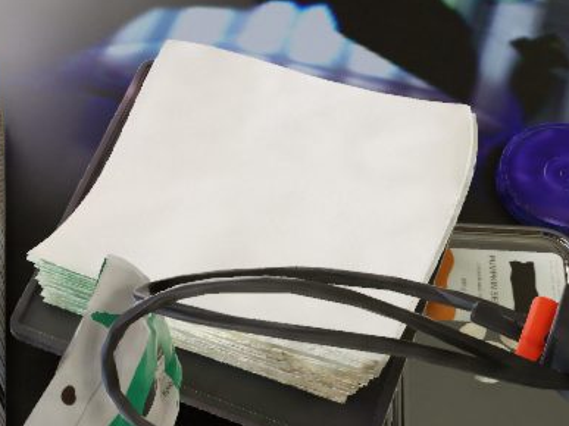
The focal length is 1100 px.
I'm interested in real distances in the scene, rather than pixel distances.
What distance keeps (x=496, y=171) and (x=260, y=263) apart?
0.725 feet

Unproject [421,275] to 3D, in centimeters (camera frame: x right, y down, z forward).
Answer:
(6.9, 3.1, 55.2)

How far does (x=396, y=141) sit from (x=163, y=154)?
5.01 inches

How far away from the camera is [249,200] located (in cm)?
58.2

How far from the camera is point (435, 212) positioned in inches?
22.48

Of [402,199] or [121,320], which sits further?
[402,199]

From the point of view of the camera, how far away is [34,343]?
0.58m

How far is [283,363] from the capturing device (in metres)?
0.55

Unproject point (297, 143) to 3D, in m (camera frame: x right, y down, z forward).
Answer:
(0.007, -0.038, 0.607)

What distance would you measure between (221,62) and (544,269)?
228 mm

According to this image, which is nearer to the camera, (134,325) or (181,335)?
(134,325)

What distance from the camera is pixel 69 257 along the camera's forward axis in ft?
1.82

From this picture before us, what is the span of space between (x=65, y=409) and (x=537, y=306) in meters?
0.17

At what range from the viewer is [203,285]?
1.222ft

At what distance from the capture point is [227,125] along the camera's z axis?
0.61 metres

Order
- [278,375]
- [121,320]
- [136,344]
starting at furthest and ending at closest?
[278,375] > [136,344] > [121,320]

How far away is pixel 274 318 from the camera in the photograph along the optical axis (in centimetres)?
53.9
